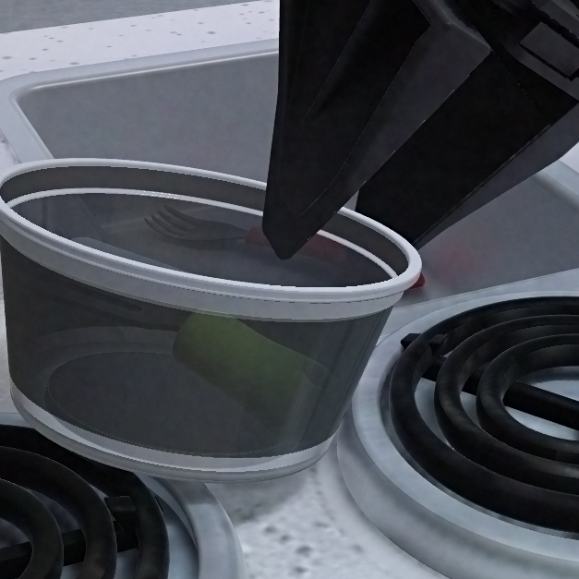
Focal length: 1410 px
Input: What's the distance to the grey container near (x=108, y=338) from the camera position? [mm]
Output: 311 mm.
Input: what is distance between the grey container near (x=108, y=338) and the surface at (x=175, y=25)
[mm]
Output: 402 mm.
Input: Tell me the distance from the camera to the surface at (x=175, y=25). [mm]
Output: 688 mm.
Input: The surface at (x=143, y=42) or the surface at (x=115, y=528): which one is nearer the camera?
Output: The surface at (x=115, y=528).
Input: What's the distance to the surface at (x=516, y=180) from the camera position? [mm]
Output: 397 mm.
